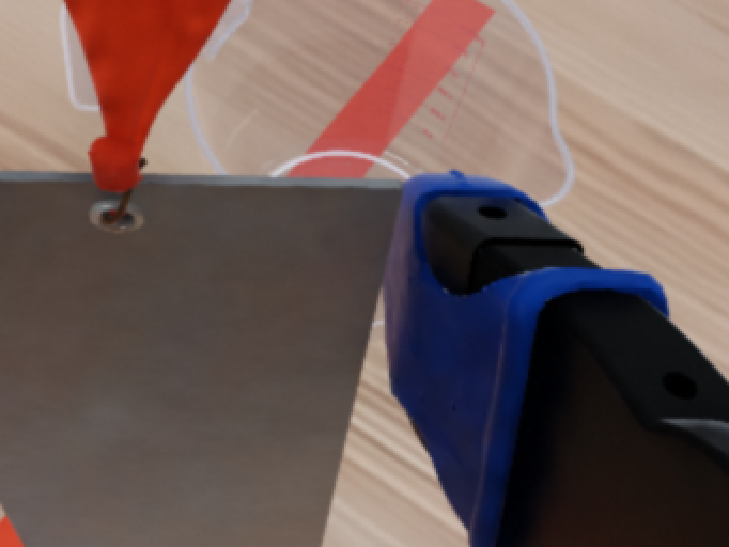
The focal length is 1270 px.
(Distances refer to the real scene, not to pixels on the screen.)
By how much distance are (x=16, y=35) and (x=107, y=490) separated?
11.44 inches

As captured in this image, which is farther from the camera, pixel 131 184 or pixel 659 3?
pixel 659 3

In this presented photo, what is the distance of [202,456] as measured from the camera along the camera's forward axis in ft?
0.48

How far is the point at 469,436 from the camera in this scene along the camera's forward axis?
0.359 ft

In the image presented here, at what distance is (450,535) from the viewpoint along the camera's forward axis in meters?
0.36

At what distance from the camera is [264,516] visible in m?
0.17

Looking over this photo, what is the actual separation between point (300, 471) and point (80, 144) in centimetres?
26.8

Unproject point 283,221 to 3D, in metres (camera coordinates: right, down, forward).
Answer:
(-0.006, -0.004, 0.098)

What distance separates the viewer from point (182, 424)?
138 millimetres

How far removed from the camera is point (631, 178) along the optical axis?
41.5cm

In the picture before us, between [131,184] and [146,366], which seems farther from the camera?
[146,366]

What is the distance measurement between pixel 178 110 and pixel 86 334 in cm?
30.1

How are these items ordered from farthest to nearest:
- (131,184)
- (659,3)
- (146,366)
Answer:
1. (659,3)
2. (146,366)
3. (131,184)

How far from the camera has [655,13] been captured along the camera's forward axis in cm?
44.7

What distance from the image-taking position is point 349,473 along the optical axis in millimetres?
362

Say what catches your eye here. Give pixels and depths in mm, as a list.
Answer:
- grey metal plate (214, 394): 130 mm

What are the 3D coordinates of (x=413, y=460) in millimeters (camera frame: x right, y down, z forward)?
(14, 53, 365)
